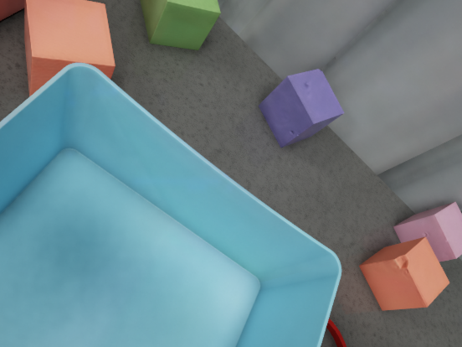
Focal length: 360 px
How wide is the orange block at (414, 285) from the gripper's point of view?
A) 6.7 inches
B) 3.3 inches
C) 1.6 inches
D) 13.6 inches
B
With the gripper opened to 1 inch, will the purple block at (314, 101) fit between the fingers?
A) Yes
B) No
B
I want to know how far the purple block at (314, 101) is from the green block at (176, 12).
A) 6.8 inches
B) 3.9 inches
A
